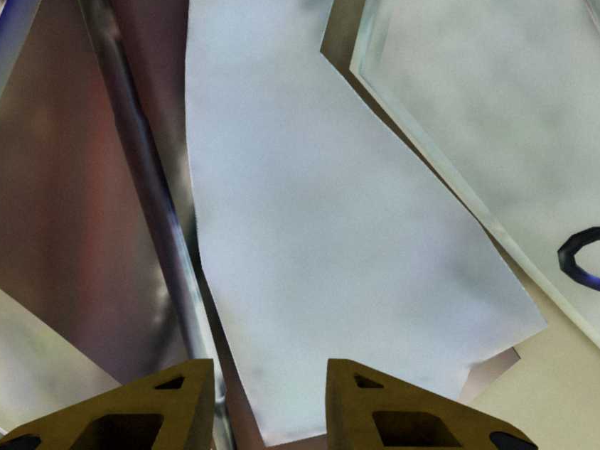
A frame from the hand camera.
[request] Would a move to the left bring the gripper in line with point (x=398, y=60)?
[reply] No.
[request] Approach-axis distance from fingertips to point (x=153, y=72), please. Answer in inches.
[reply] 2
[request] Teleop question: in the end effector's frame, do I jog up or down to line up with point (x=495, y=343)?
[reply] down
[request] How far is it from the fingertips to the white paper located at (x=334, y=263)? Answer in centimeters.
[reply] 4
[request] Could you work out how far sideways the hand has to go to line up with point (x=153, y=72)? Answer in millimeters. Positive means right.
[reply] -32
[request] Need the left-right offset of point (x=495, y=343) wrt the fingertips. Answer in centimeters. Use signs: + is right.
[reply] 7
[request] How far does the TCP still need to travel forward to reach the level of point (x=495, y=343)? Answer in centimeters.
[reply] 3
